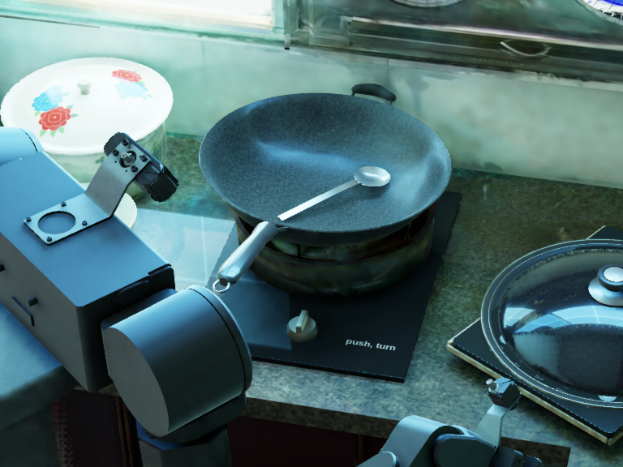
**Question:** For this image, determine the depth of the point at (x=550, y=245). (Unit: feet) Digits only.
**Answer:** 8.8

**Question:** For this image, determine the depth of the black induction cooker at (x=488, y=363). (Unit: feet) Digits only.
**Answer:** 8.2

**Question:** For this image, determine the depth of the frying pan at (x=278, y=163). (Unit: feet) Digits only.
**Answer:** 9.1

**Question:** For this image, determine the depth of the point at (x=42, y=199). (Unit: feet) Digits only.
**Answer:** 6.4

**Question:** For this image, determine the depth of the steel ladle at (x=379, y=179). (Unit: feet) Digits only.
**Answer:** 9.1

